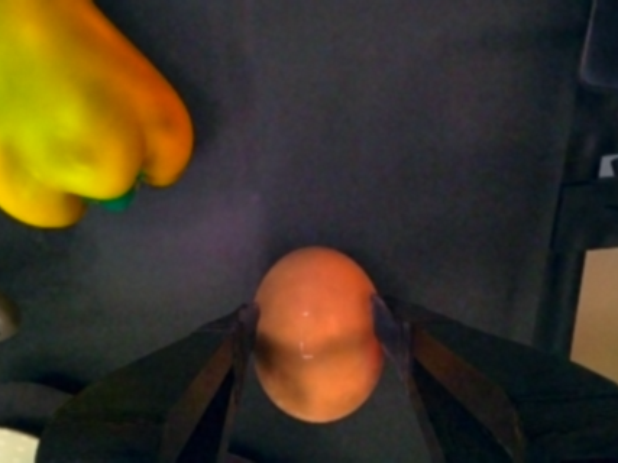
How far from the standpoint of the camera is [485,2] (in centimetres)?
12.1

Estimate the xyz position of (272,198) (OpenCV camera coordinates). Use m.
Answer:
(-0.012, -0.011, 0.144)

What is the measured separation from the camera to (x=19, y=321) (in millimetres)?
126

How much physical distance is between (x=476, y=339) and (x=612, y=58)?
3.09 inches

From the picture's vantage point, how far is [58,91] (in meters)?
0.08

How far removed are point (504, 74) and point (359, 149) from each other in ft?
0.15

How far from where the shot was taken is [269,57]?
126mm

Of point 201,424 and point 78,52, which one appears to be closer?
point 78,52

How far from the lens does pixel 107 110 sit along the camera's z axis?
87mm

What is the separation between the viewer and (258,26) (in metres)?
0.12

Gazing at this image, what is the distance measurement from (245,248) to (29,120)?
80mm

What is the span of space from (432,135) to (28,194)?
11.1 cm

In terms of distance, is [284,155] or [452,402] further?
[284,155]

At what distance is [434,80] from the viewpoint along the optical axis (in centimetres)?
13.0

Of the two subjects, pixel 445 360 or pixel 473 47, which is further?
pixel 473 47

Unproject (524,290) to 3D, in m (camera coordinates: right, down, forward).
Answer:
(0.078, 0.021, 0.159)

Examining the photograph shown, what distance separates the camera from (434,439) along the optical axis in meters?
0.11

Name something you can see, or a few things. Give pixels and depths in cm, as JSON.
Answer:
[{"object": "yellow bell pepper", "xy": [91, 136], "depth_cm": 8.5}]
